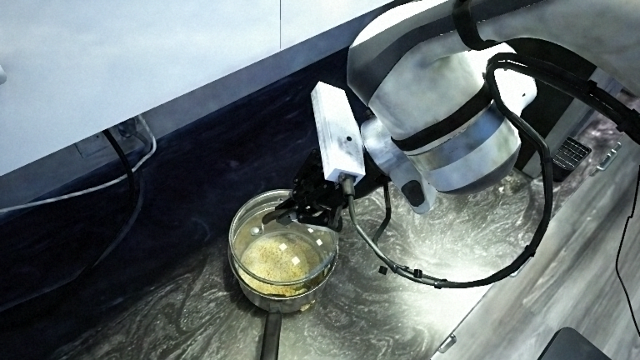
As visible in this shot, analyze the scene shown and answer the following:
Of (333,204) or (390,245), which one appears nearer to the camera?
(333,204)

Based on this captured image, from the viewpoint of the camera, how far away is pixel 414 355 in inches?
25.73

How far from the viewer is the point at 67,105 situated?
264 mm

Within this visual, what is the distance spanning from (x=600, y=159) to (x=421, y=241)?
1.753 ft

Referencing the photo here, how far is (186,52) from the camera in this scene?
301mm

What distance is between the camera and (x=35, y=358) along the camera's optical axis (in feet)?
2.000

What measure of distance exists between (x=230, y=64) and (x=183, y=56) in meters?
0.046

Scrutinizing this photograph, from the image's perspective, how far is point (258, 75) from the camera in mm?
850

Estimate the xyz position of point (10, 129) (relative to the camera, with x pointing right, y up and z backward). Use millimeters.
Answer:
(-191, 31, -249)

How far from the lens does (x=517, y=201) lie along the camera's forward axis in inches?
34.19

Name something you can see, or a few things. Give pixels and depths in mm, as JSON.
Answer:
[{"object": "black power cord", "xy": [105, 246], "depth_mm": 692}, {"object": "silver pot", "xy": [272, 347], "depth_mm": 531}]

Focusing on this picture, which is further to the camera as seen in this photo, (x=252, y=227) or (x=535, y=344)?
(x=535, y=344)

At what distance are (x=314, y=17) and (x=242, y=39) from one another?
8.1cm

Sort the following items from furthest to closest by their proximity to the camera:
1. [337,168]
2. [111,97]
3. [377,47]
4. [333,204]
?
[333,204], [337,168], [377,47], [111,97]

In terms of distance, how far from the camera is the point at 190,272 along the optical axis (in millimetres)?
714

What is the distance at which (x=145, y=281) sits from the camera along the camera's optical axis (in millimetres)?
697

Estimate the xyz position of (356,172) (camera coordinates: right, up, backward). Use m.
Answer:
(0.036, 0.007, -0.405)

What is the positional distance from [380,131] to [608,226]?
1999 mm
